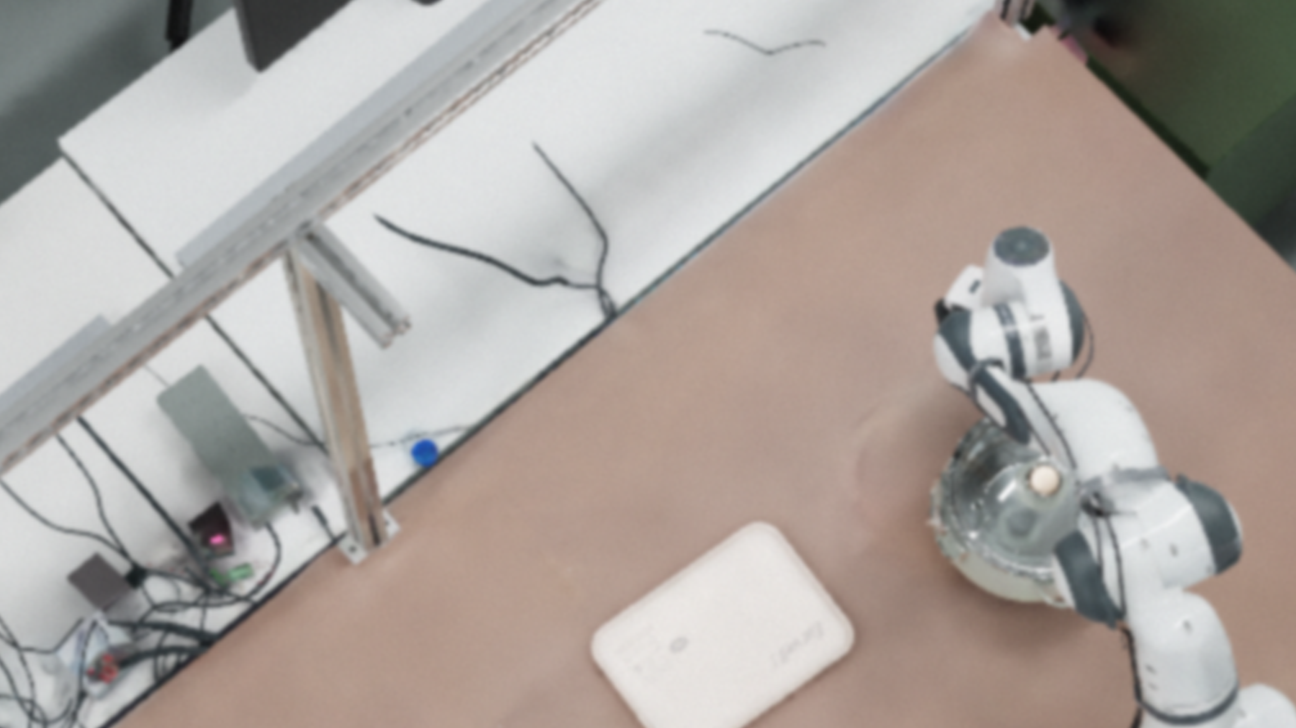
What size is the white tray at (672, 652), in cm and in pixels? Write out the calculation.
Physical size ≈ 30.6 cm
Edge pixels: (630, 706), (813, 576)
Size in pixels = √((813 − 630)² + (706 − 576)²) = 224 px
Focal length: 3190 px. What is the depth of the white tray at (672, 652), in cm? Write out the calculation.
Depth = focal length × physical size ÷ size in pixels = 3190 × 30.6 ÷ 224 = 435.8 cm
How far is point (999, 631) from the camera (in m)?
4.28
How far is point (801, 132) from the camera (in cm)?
455.3
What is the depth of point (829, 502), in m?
4.35
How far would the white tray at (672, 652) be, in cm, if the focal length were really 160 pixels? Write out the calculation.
Depth = focal length × physical size ÷ size in pixels = 160 × 30.6 ÷ 224 = 21.9 cm
